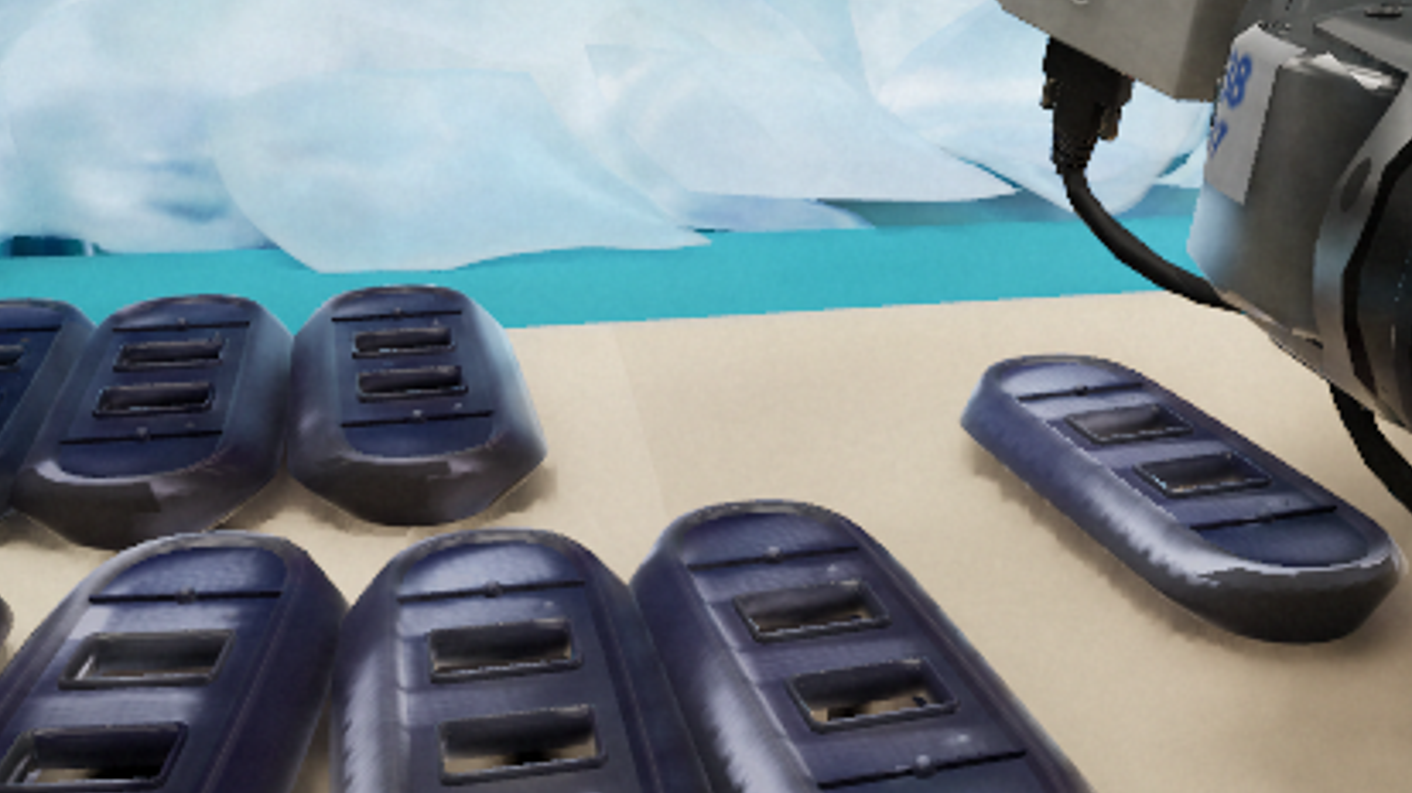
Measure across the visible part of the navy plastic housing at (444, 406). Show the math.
Actual span: about 6.2 cm
Edge pixels: (288, 406), (535, 406)
Span in pixels = 535 - 288 = 247 px
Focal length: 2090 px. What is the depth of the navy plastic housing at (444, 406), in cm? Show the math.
Depth = focal length * actual span / span in pixels = 2090 * 6.2 / 247 = 52.5 cm
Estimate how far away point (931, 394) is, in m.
0.590
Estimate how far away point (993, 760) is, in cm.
34.7
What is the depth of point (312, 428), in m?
0.504
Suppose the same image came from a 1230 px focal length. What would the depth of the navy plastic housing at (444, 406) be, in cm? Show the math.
Depth = focal length * actual span / span in pixels = 1230 * 6.2 / 247 = 30.9 cm
